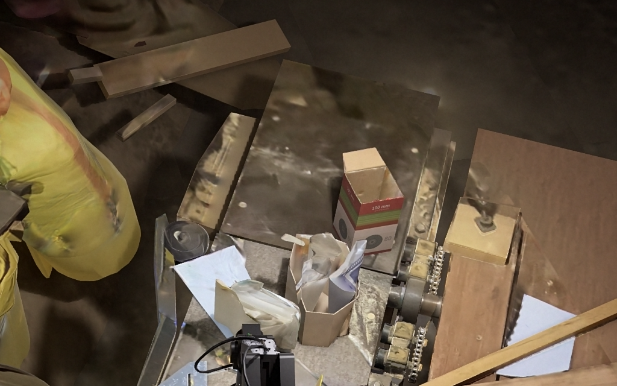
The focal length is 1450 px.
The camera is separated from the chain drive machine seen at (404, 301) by 11ft.
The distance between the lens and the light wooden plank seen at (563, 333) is 11ft.
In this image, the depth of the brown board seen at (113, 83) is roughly 14ft.
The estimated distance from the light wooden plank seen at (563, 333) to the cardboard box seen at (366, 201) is 2ft.
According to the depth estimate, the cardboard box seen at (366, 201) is 11ft from the camera.
